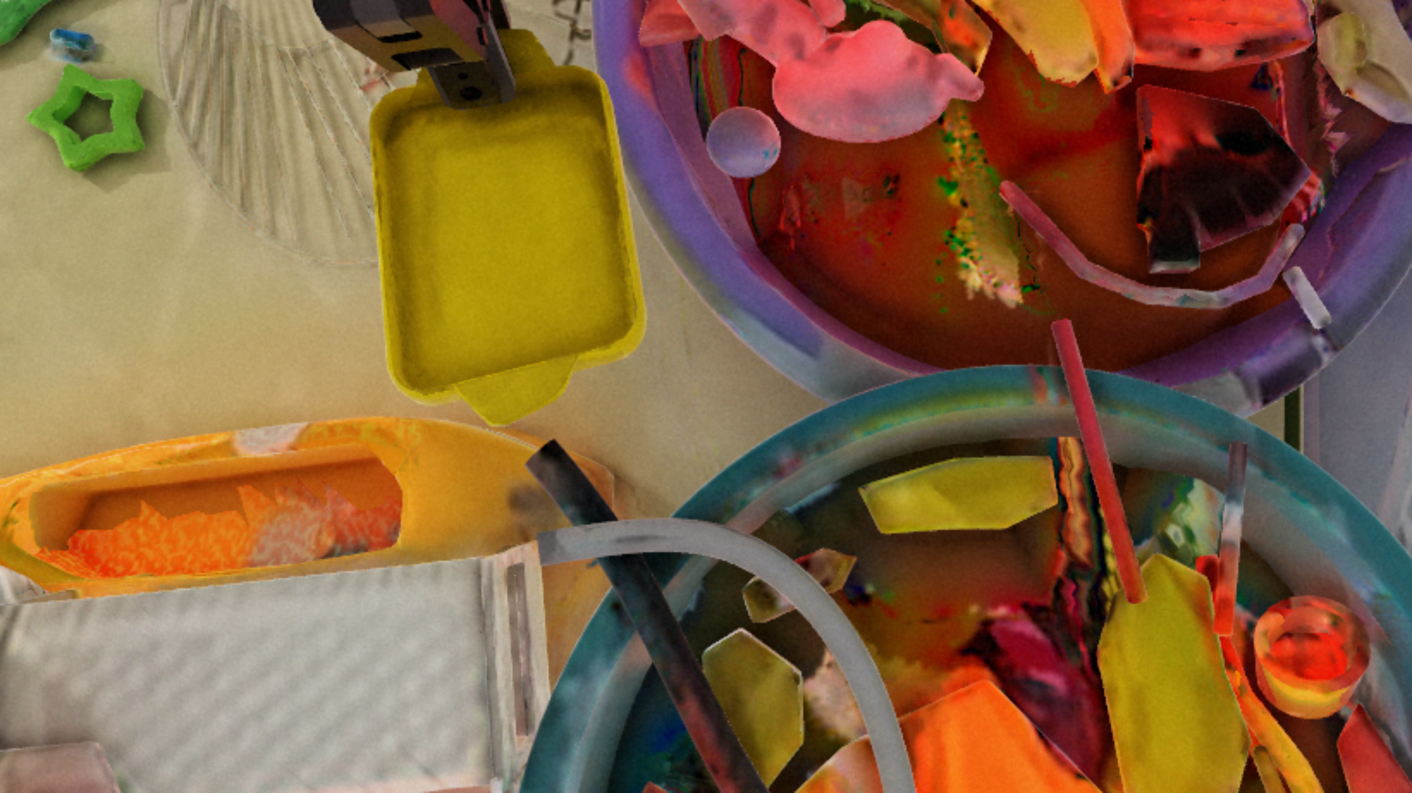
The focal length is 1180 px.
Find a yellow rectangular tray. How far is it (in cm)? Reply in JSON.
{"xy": [525, 205], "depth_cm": 36.0}
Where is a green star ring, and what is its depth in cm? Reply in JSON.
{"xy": [71, 88], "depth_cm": 52.7}
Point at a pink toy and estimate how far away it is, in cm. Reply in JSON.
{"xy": [872, 66], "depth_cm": 39.9}
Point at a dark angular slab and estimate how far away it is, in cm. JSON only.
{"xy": [1249, 178], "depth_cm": 43.9}
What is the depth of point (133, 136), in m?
0.53
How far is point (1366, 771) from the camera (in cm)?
45.1
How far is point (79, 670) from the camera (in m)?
0.39
